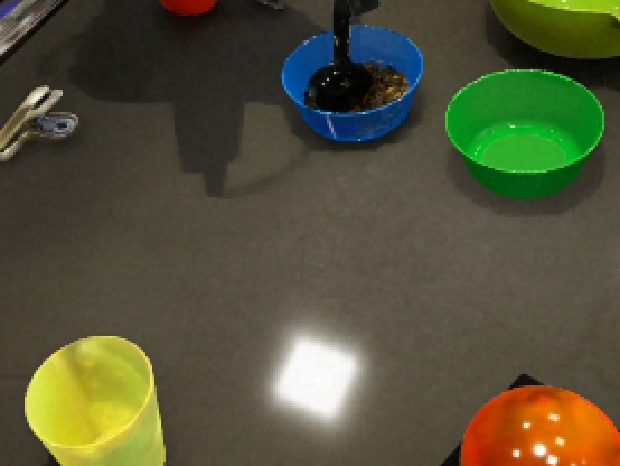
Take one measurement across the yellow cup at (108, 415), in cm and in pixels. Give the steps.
Real span: about 7.1 cm
Opposite edges: (56, 459), (154, 377)
Span in the image = sqrt((154 - 56)^2 + (459 - 377)^2) = 128 px
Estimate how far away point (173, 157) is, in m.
0.89
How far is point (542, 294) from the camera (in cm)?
73.0
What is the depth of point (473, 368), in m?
0.69
